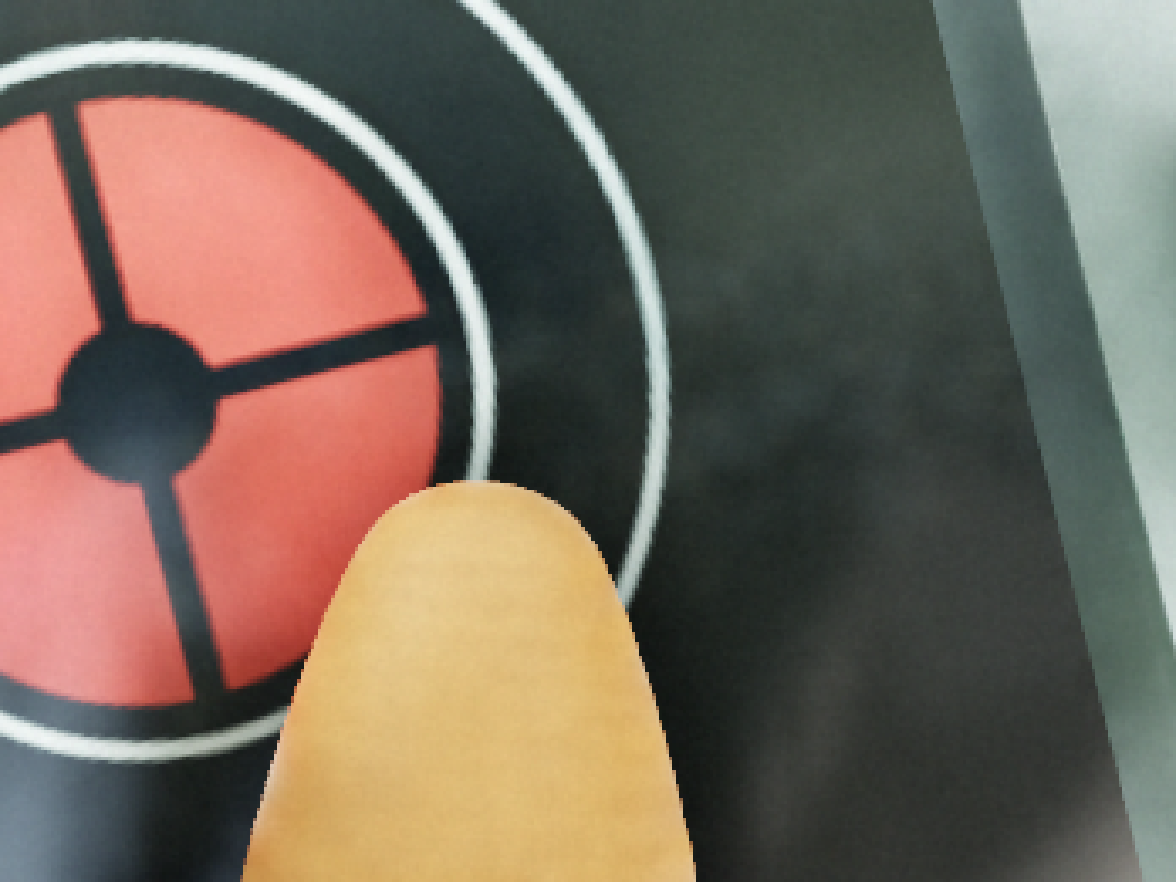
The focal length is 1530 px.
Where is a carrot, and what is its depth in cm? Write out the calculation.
Pixel: (498, 697)
Edge pixels: (256, 819), (681, 819)
Apparent span = 681 - 256 = 425 px
True span: about 3.0 cm
Depth = focal length * true span / apparent span = 1530 * 3.0 / 425 = 10.8 cm
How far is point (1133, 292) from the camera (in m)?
0.134
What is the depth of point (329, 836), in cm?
10.1
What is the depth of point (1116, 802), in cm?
13.1
